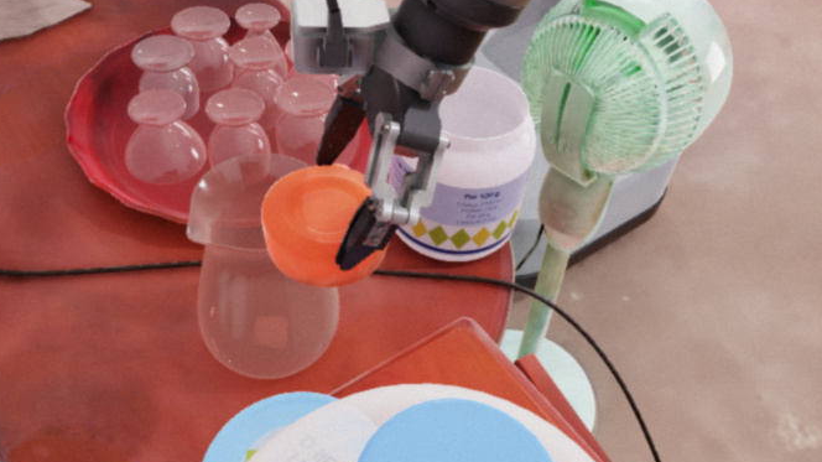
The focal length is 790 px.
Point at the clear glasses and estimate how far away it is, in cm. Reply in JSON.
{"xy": [166, 156], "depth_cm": 82.9}
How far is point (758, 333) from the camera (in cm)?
163.6
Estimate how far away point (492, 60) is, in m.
1.55
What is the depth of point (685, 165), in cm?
196.4
